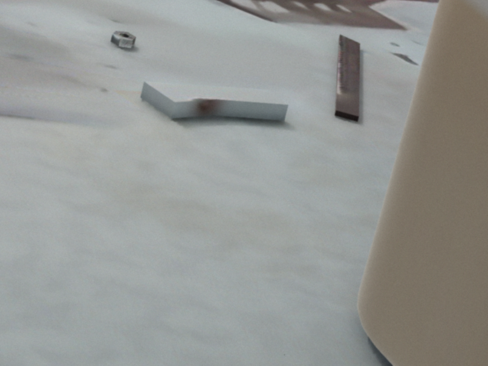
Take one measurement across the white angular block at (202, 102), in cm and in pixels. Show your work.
Physical size ≈ 10.2 cm
Endpoints: (142, 98), (287, 108)
Apparent size = √((287 − 142)² + (108 − 98)²) = 145 px
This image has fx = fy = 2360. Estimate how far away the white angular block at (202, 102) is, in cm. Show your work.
Distance from the camera = focal length × physical size ÷ apparent size = 2360 × 10.2 ÷ 145 = 166.0 cm
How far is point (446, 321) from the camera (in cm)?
125.4
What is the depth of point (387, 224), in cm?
131.7
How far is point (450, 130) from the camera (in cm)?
125.7
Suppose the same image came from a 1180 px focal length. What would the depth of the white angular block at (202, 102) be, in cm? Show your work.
Distance from the camera = focal length × physical size ÷ apparent size = 1180 × 10.2 ÷ 145 = 83.0 cm
